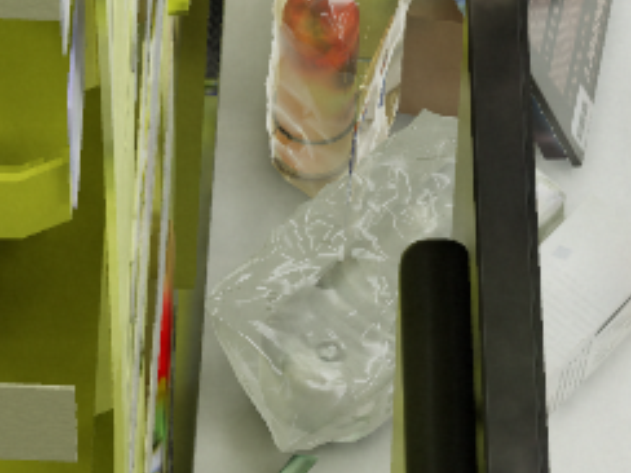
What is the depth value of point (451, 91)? Around 2.35 m.
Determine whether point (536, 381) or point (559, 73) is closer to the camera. Point (536, 381).
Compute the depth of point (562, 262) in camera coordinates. Around 2.28 m.
